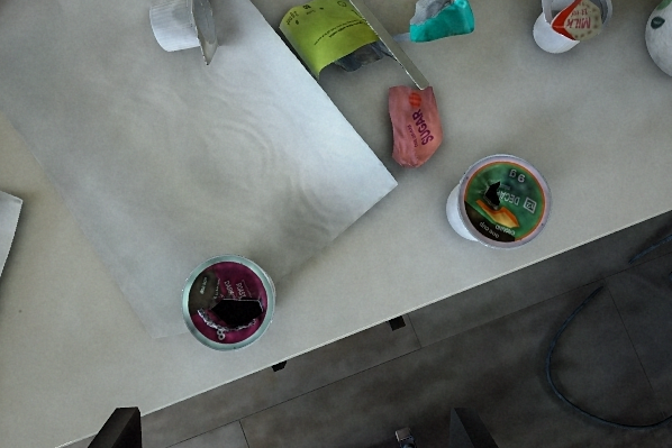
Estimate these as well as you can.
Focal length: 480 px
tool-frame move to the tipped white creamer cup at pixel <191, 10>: 0.06 metres to the left / 0.15 metres up / 0.15 metres forward
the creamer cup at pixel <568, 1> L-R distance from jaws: 0.16 metres to the right
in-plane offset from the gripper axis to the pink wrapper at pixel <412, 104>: 0.07 metres to the right / 0.10 metres up
